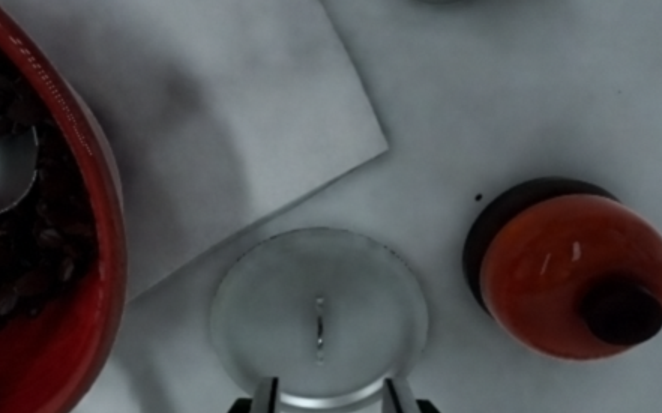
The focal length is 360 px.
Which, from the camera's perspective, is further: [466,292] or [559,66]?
[466,292]

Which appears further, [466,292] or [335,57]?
[466,292]

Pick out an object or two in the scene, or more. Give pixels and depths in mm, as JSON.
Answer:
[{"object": "orange dome", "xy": [547, 298], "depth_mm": 134}]

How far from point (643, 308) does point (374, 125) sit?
103 millimetres

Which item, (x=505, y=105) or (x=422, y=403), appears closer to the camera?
(x=422, y=403)

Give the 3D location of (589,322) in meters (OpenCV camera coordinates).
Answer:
(0.084, 0.037, 0.130)

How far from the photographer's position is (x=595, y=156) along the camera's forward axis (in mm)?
156

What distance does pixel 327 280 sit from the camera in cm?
16.6

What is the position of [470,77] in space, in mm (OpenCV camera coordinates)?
(55, -52, 142)

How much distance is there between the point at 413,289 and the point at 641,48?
0.131 m

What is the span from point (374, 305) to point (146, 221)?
0.107 m

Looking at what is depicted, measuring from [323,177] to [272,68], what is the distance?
0.047 m

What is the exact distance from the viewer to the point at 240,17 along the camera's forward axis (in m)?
0.124

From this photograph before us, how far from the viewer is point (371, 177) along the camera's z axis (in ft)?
0.502

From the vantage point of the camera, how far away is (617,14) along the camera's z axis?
0.138m

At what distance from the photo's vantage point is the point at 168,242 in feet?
0.501

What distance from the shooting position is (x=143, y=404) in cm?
18.5

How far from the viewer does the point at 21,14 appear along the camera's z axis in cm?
11.9
